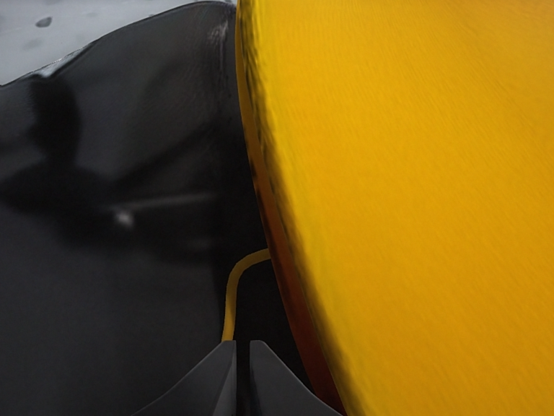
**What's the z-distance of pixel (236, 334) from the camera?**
~112 millimeters

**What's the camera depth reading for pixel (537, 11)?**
~92 millimeters

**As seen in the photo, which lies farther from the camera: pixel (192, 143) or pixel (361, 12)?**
Pixel (192, 143)

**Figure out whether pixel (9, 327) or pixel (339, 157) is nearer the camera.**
Pixel (339, 157)

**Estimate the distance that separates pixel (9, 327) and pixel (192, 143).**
~89 millimeters

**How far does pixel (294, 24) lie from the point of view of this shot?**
~74 millimeters

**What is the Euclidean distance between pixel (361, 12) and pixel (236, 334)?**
~95 millimeters

